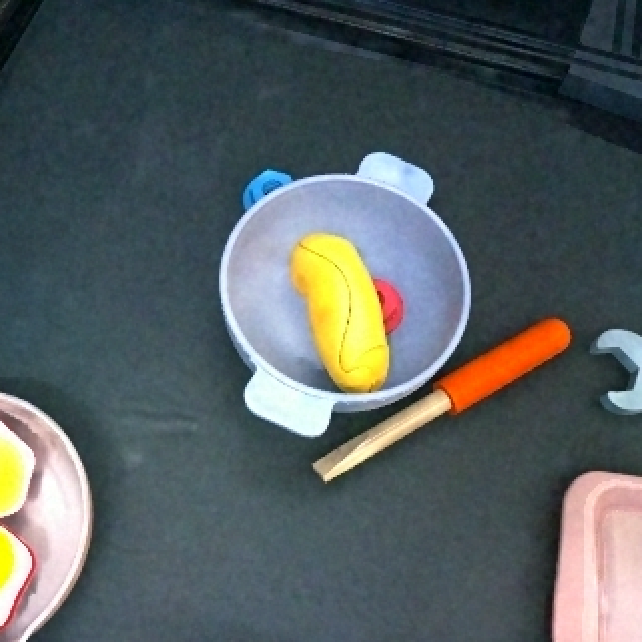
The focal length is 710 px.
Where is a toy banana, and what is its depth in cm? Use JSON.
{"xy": [338, 299], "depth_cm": 33.4}
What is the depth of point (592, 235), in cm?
41.7
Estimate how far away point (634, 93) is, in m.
0.440
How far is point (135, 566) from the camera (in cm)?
32.7
